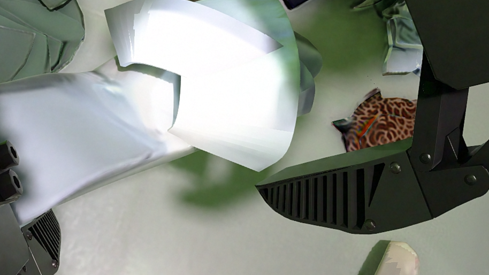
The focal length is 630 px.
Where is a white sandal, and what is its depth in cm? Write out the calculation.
Position in the image: (230, 94)
Edges: (134, 0), (170, 161)
Apparent size = sqrt((170 - 134)^2 + (161 - 0)^2) = 165 px
True size ≈ 7.9 cm
Depth = focal length * true size / apparent size = 630 * 7.9 / 165 = 30.2 cm
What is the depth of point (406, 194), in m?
0.190
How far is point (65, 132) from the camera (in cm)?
25.1
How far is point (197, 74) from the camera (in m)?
0.296
